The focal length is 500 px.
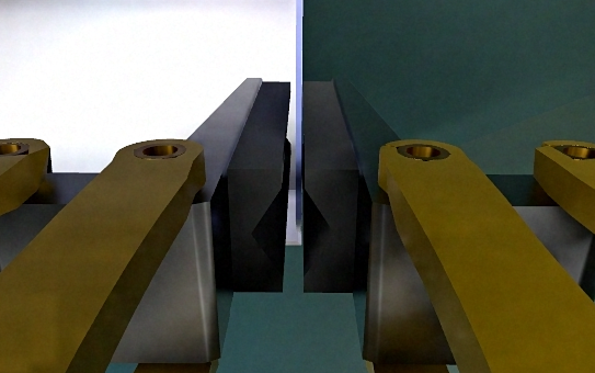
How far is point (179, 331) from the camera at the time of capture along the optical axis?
0.06 metres

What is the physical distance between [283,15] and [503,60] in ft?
0.41

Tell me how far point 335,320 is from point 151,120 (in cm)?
14.9

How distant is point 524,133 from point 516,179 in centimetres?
23.0

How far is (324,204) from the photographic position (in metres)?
0.07

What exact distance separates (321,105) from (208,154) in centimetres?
3.9

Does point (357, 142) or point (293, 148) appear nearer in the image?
point (357, 142)

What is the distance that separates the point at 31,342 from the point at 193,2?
0.699 feet

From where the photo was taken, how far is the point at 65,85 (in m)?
0.22

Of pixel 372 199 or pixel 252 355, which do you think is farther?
pixel 252 355

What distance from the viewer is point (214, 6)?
8.58 inches

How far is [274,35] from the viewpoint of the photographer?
0.719 ft

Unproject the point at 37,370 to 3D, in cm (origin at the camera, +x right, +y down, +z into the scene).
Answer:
(-1.3, 0.9, 2.5)

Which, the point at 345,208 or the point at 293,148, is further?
the point at 293,148

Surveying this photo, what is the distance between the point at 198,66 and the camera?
0.724 feet

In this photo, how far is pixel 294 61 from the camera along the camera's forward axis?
22.0 centimetres

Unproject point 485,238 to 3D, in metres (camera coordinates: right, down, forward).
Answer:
(0.014, 0.004, 0.038)

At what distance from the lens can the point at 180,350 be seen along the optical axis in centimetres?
6.2

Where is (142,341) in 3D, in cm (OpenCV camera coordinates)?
(-1.9, 1.9, 6.2)

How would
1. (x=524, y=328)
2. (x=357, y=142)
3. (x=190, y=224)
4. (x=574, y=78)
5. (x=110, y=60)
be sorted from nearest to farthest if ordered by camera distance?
(x=524, y=328)
(x=190, y=224)
(x=357, y=142)
(x=110, y=60)
(x=574, y=78)

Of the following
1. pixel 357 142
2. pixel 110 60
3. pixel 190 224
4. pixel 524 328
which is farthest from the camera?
pixel 110 60

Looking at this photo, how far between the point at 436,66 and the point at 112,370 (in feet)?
0.81

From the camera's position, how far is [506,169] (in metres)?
0.27
